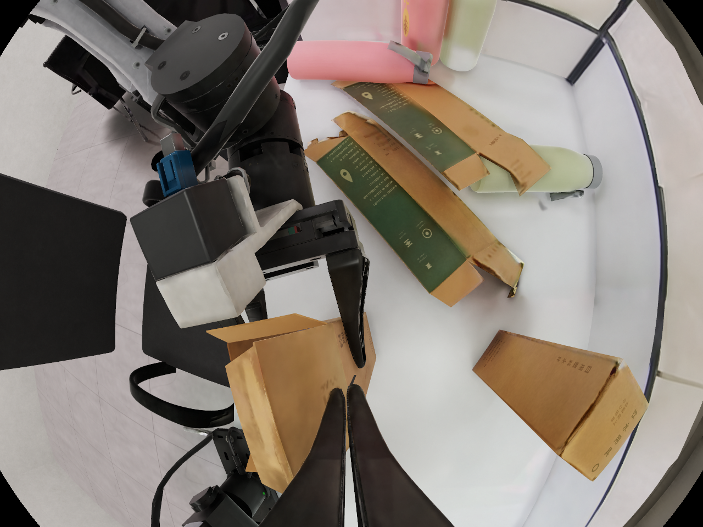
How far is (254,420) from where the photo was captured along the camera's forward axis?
0.251ft

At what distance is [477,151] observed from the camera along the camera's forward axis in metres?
0.270

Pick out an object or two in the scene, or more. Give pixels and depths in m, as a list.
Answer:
- cardboard box [363, 170]: 0.311 m
- standing brown box [597, 399]: 0.110 m

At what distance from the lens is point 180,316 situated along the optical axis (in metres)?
0.087

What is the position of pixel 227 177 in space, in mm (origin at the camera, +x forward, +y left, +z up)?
(119, 59, 41)

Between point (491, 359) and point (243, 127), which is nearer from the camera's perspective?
point (243, 127)

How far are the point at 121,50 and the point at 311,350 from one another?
22.7cm

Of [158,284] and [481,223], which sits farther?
[481,223]

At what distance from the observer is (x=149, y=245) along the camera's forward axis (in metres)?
0.077

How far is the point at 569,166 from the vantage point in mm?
257

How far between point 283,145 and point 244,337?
0.120m

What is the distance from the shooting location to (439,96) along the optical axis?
30.9 centimetres

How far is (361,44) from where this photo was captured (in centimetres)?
29.8

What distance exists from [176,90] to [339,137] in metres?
0.244

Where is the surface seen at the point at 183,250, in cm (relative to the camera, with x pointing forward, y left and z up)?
(7.7, 5.3, 0.4)

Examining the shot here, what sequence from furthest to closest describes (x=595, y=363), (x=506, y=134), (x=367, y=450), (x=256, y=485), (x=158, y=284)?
(x=256, y=485) → (x=506, y=134) → (x=595, y=363) → (x=158, y=284) → (x=367, y=450)

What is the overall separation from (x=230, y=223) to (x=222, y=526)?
0.327 m

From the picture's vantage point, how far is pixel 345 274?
5.94 inches
